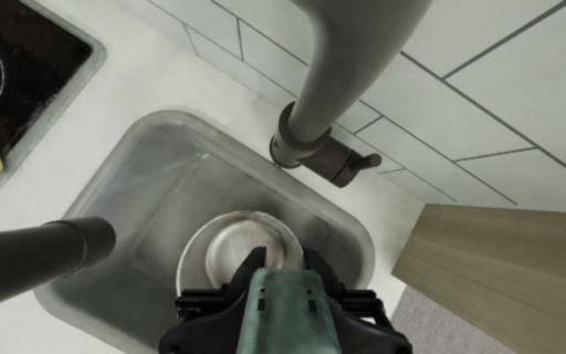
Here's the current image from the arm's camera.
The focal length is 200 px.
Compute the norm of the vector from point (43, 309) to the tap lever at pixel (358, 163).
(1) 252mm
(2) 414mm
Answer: 1
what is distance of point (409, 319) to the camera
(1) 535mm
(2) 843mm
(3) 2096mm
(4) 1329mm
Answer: 2
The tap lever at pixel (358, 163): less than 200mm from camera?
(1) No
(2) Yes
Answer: 2
